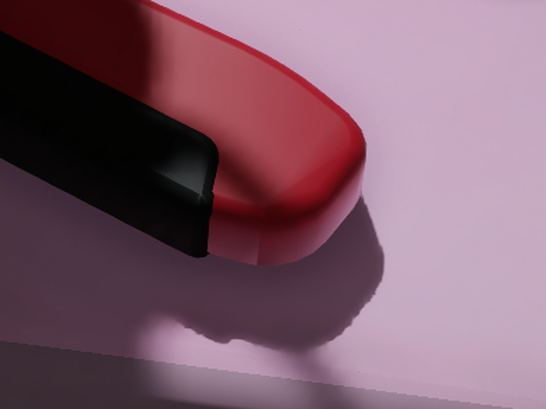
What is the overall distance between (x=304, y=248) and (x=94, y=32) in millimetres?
48

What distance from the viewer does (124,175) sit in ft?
1.786

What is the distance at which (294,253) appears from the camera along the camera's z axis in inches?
21.63

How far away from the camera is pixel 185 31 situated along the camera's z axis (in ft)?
1.831

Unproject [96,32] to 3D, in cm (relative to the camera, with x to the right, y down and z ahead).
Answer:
(-2.8, -2.7, 55.7)

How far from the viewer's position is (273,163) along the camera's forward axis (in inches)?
21.48

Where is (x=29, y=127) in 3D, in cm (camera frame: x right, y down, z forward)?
(-3.8, -1.2, 54.8)

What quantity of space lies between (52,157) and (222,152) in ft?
0.090

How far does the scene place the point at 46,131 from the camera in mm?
547

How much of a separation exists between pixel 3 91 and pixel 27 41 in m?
0.011

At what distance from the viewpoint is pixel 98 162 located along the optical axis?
0.545m

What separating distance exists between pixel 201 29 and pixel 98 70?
18 millimetres

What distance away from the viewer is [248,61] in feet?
1.823

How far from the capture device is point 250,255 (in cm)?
54.9

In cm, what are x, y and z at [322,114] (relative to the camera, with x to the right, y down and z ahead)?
(0.8, -1.4, 55.1)

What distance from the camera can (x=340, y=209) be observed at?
551mm
